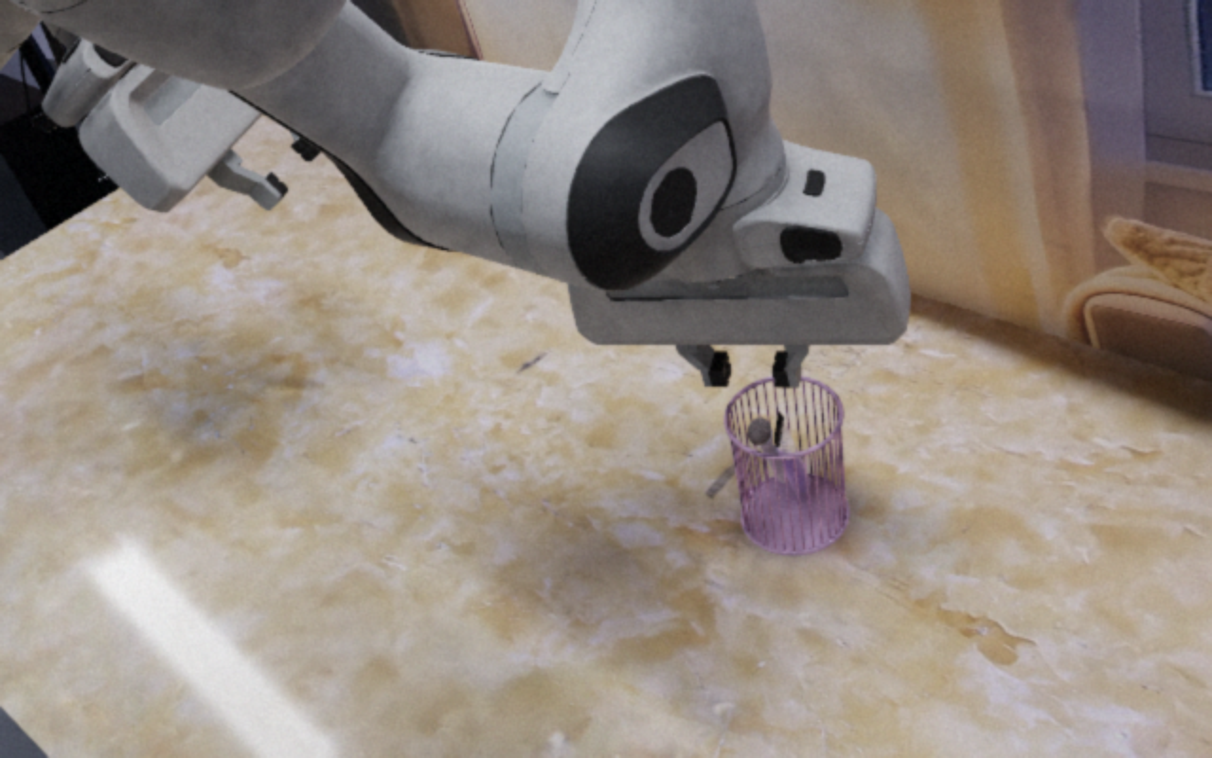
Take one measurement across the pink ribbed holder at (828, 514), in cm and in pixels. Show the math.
Actual size ≈ 7.3 cm
Edges: (734, 469), (844, 462)
Size in the image = √((844 - 734)² + (469 - 462)²) = 110 px
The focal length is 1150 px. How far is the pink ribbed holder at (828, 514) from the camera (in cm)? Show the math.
Distance = focal length × actual size / size in the image = 1150 × 7.3 / 110 = 76.3 cm
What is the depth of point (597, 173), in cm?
49.1
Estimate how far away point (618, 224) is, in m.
0.500
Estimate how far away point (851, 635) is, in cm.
74.1
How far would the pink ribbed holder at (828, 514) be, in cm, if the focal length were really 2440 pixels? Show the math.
Distance = focal length × actual size / size in the image = 2440 × 7.3 / 110 = 161.9 cm
